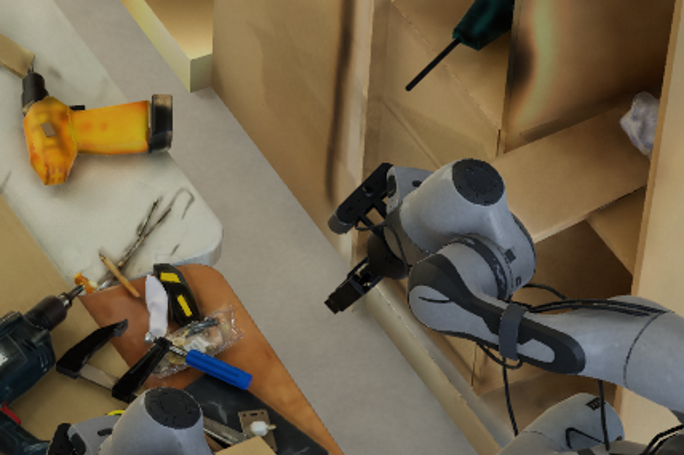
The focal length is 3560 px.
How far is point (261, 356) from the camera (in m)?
5.136
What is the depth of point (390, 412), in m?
6.178
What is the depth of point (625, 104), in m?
5.696
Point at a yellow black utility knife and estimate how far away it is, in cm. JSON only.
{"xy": [190, 313], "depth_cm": 514.6}
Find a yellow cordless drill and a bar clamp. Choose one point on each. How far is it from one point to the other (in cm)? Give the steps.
Yellow cordless drill: at (103, 130), depth: about 537.2 cm
Bar clamp: at (130, 391), depth: about 500.4 cm
Difference in the image plane: about 41.3 cm
Depth difference = 537.2 - 500.4 = 36.8 cm
Distance = sqrt(difference in the image plane^2 + depth difference^2) = sqrt(41.3^2 + 36.8^2) = 55.3 cm
